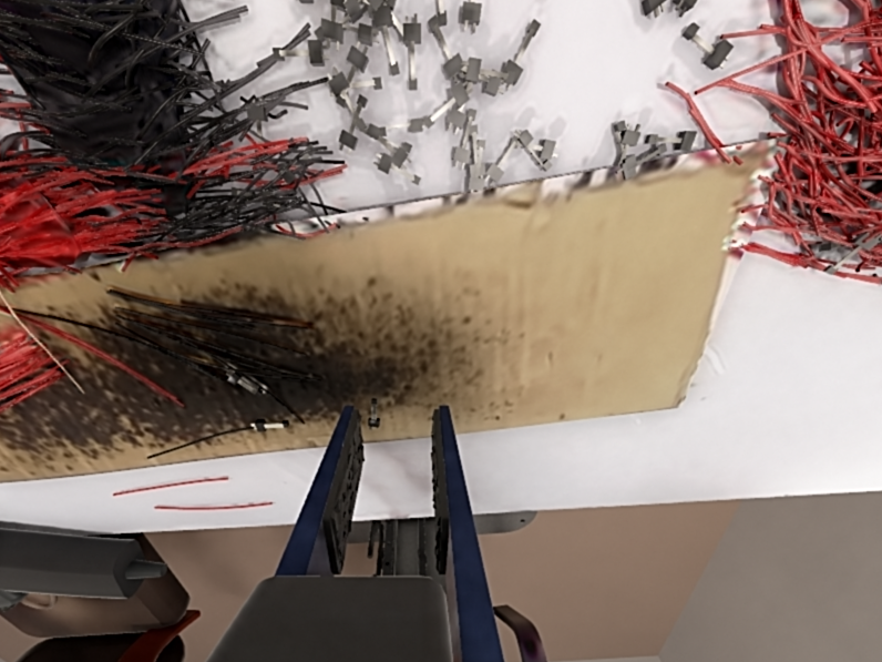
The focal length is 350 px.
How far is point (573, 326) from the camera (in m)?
0.160
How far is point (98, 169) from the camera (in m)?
0.126
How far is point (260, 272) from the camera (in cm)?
14.6
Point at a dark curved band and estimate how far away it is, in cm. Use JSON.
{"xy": [522, 631], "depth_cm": 75.7}
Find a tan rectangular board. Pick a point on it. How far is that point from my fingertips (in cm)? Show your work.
Where the fingertips would meet: at (396, 436), depth ≈ 14.0 cm
Tan rectangular board: at (490, 348), depth ≈ 16.4 cm
Ahead = object depth - fingertip depth = 16.4 - 14.0 = 2.4 cm
Right of the fingertips ≈ 4.3 cm
Down from the fingertips ≈ -3.6 cm
Total distance = √(ahead² + right² + down²) = √(2.4² + 4.3² + (-3.6)²) = 6.1 cm
